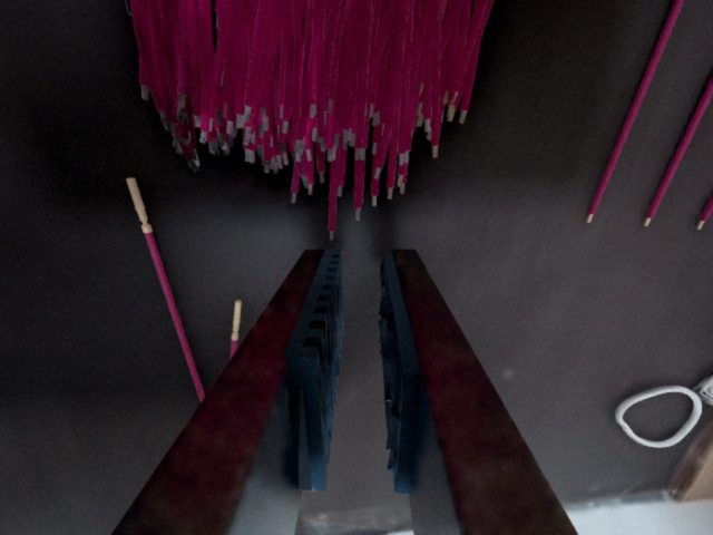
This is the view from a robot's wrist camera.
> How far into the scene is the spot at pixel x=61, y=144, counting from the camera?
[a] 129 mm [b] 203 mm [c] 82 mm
[c] 82 mm
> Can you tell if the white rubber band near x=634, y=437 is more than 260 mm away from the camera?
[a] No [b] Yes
[a] No
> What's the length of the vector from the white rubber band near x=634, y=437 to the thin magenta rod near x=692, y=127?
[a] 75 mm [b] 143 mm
[b] 143 mm
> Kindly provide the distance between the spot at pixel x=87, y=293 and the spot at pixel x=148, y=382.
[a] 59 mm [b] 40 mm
[b] 40 mm
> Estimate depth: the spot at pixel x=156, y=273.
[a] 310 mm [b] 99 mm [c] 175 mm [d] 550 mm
[b] 99 mm
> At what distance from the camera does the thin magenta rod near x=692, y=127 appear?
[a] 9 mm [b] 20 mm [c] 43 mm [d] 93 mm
[d] 93 mm
